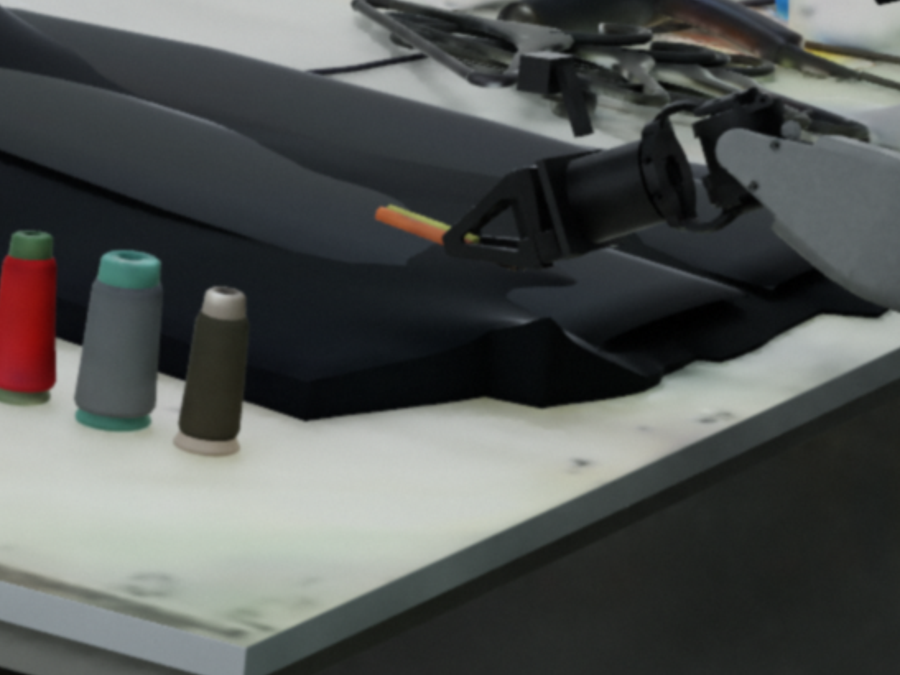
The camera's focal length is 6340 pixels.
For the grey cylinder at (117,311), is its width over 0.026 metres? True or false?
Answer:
true
